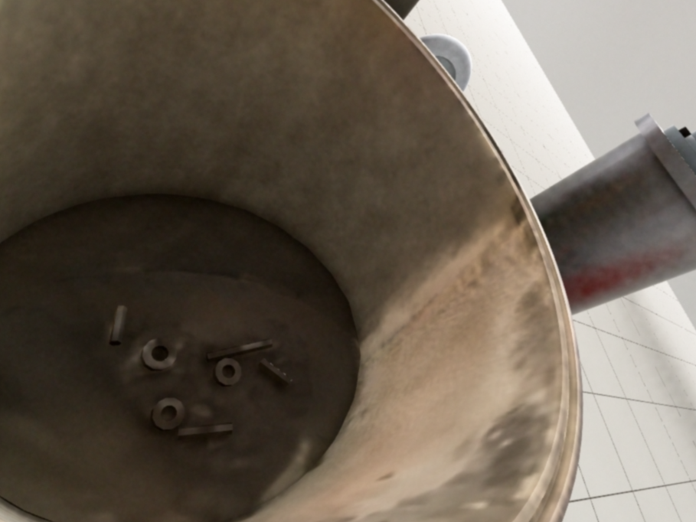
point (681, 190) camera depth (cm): 37
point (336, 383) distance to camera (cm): 19
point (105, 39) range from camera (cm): 14
